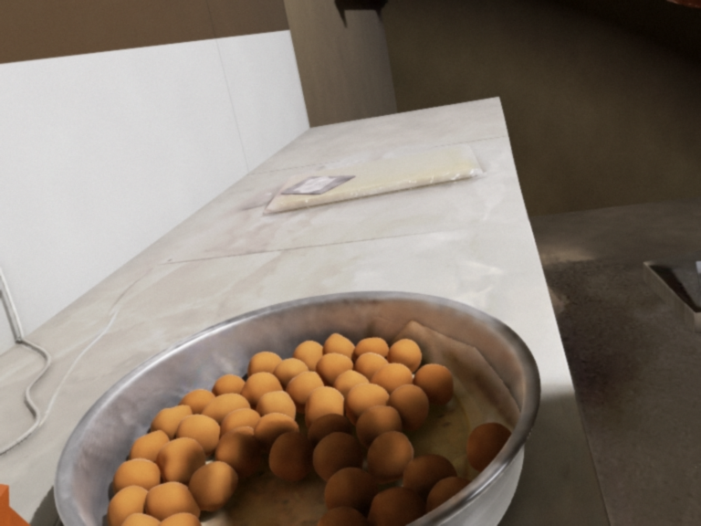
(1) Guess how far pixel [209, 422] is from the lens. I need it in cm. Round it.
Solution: It's roughly 39 centimetres from the lens.
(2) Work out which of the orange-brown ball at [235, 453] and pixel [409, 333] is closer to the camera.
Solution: That's the orange-brown ball at [235, 453].
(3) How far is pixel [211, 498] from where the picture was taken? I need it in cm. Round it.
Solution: Somewhere near 34 centimetres.
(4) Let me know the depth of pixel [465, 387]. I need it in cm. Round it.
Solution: Roughly 42 centimetres.
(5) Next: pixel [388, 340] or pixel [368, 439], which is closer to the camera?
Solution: The nearer one is pixel [368, 439].
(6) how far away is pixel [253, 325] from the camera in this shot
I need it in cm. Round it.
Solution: Around 48 centimetres.
